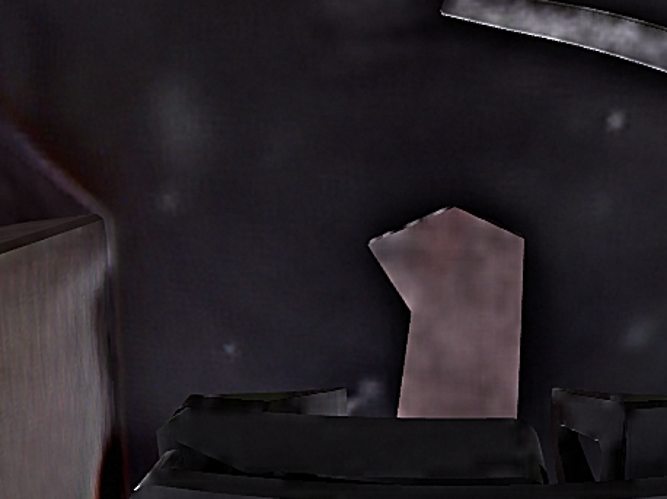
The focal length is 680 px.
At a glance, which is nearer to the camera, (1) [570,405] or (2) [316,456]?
(2) [316,456]

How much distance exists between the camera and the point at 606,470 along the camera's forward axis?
130 mm

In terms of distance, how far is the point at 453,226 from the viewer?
18.4cm

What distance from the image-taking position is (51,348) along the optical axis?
0.189 m

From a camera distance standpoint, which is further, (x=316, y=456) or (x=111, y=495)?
(x=111, y=495)

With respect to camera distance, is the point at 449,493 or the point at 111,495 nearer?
the point at 449,493

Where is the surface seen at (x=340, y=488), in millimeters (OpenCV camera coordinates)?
(0, 37, 103)

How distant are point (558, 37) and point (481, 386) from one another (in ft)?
0.341

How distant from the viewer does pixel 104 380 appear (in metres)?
0.225

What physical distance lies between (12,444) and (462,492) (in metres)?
0.133

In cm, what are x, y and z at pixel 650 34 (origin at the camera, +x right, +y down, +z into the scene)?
(7.8, -5.3, 15.0)

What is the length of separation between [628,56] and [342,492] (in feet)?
0.410

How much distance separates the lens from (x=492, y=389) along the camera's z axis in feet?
0.652

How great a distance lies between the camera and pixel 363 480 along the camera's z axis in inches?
4.09

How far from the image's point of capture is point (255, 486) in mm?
104

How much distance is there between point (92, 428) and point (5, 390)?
56 mm

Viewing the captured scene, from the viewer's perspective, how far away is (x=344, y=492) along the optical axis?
10.2 cm

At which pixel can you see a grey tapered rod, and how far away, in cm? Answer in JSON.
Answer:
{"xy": [501, 9], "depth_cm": 15.7}
